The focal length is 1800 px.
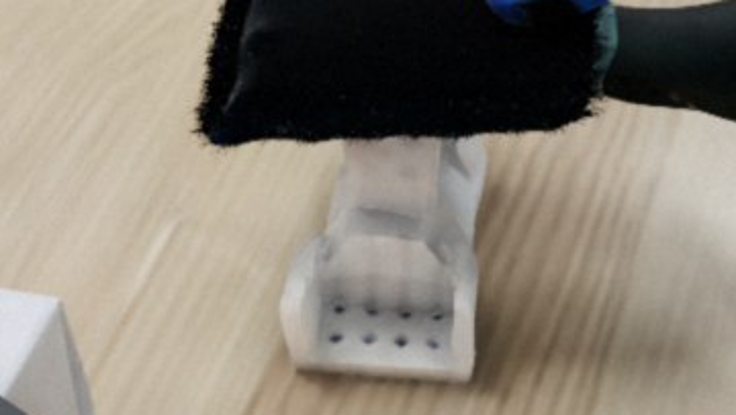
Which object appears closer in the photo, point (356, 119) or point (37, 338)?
point (37, 338)

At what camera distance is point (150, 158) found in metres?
0.515

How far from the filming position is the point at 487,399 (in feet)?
1.452

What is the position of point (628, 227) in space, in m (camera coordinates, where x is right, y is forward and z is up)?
(0.071, 0.488, -0.006)

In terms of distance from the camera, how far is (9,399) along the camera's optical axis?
1.129ft

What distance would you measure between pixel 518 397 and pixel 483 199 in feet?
0.243

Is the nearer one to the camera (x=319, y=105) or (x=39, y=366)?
(x=39, y=366)

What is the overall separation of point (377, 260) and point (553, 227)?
0.064m

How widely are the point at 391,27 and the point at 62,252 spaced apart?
11.3cm

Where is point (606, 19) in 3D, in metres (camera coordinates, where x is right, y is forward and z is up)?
(0.059, 0.448, 0.047)

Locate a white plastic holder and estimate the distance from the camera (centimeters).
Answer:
(401, 232), 44.4 centimeters

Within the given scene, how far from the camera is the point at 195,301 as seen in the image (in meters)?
0.471

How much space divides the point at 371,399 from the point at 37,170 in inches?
5.12

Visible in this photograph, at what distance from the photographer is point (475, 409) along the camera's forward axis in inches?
17.33

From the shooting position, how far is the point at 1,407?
1.078ft

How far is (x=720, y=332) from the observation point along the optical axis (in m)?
0.458

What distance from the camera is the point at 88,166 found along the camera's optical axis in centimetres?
51.3

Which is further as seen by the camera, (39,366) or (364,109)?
(364,109)
